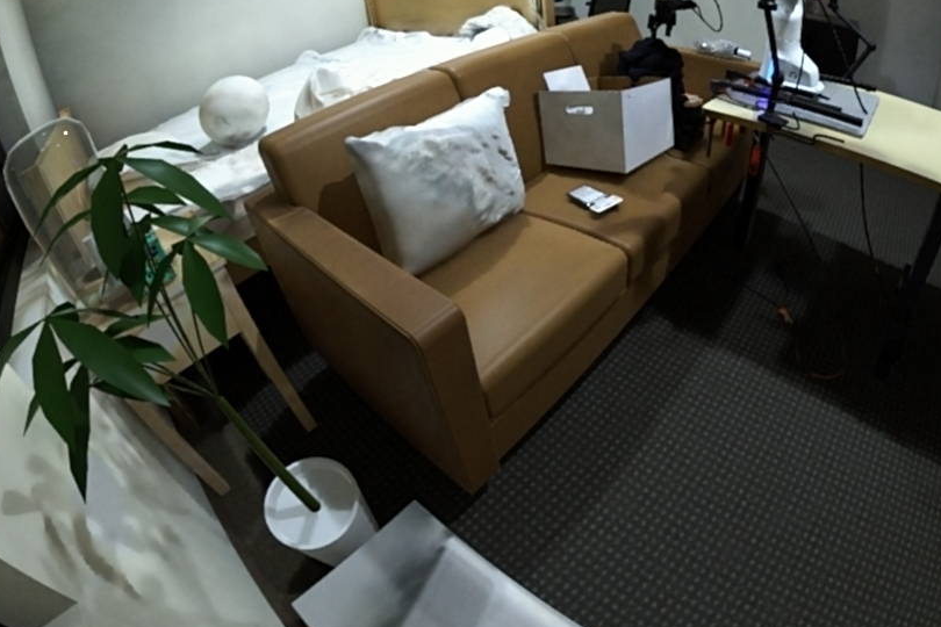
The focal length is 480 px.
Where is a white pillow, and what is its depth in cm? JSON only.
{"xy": [436, 203], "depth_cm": 111.7}
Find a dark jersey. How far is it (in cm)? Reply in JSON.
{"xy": [639, 65], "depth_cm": 167.6}
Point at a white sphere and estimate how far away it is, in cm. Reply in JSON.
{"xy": [248, 100], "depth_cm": 154.3}
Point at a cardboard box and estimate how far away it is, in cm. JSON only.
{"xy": [608, 132], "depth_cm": 141.9}
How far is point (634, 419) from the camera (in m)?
1.299
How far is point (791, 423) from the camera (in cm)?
118.9
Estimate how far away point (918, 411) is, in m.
1.090
